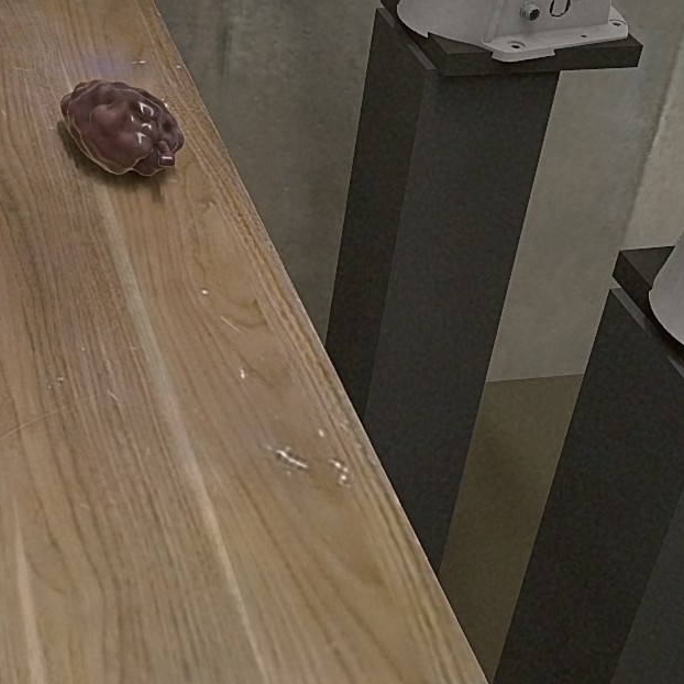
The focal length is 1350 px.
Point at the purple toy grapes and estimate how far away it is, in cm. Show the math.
Position in the image: (119, 136)
Edge pixels: (85, 154), (160, 99)
Size in the image = √((160 - 85)² + (154 - 99)²) = 93 px
Real size ≈ 7.2 cm
Depth = focal length · real size / size in the image = 1350 · 7.2 / 93 = 104.5 cm
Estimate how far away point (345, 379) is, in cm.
155.2
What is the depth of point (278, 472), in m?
0.79
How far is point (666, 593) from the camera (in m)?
0.98
